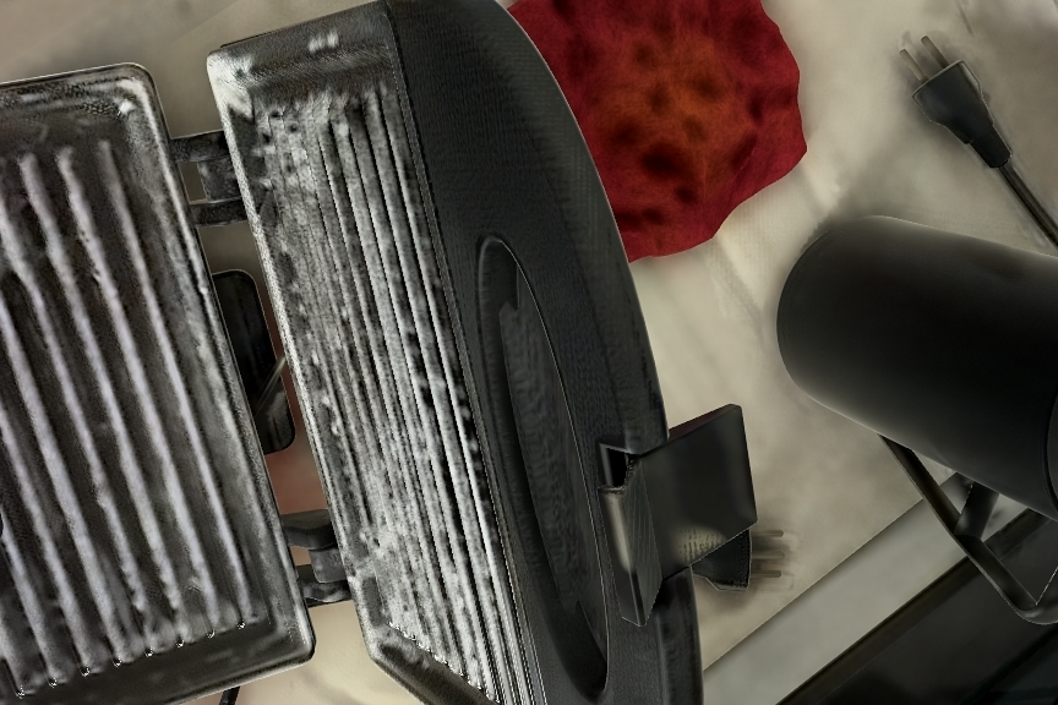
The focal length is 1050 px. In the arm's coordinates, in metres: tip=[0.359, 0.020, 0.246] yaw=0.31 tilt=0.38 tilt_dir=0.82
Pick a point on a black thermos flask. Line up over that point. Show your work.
Black thermos flask: pixel (941, 327)
Going straight down, the gripper lands at: (338, 170)
Gap right in the image ≈ 0.200 m
Gap up in the image ≈ -0.063 m
Image right, in the arm's axes = (cos(yaw), sin(yaw)) = (cos(0.31), sin(0.31)) = (0.952, 0.305)
Image up, in the arm's axes = (-sin(yaw), cos(yaw)) = (-0.305, 0.952)
Move = gap right * image right + gap up * image up = 0.200 * (0.952, 0.305) + (-0.063) * (-0.305, 0.952) = (0.210, 0.001) m
New position = tip + move = (0.359, 0.020) + (0.210, 0.001) = (0.569, 0.021) m
Length of the move = sqrt(0.210^2 + 0.001^2) = 0.210 m
Already lined up (within 0.02 m)? 0.210 >= 0.02, so no
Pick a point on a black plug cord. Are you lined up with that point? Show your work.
Black plug cord: pixel (958, 110)
Going straight down, the gripper lands at: (338, 170)
Gap right in the image ≈ 0.264 m
Gap up in the image ≈ 0.008 m
Image right, in the arm's axes = (cos(yaw), sin(yaw)) = (cos(0.31), sin(0.31)) = (0.952, 0.305)
Image up, in the arm's axes = (-sin(yaw), cos(yaw)) = (-0.305, 0.952)
Move = gap right * image right + gap up * image up = 0.264 * (0.952, 0.305) + 0.008 * (-0.305, 0.952) = (0.249, 0.088) m
New position = tip + move = (0.359, 0.020) + (0.249, 0.088) = (0.608, 0.108) m
Length of the move = sqrt(0.249^2 + 0.088^2) = 0.264 m
Lined up (within 0.02 m)? 0.264 >= 0.02, so no
